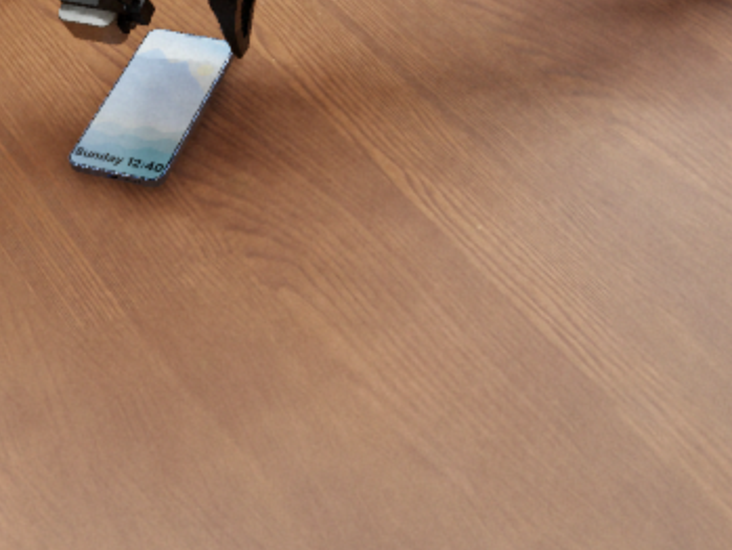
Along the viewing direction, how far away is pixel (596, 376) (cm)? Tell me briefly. Approximately 73.3 centimetres.
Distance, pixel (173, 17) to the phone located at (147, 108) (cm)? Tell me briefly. Straight line: 11.8 centimetres.
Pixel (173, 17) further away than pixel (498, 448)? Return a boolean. true
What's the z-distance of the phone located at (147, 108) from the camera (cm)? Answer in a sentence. The camera is 88.3 centimetres from the phone located at (147, 108).
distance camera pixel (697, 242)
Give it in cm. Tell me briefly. Maybe 79.9 centimetres.
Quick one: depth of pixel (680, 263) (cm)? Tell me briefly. Around 78.8 centimetres.
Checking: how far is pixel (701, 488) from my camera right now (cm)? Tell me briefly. Approximately 68.4 centimetres.
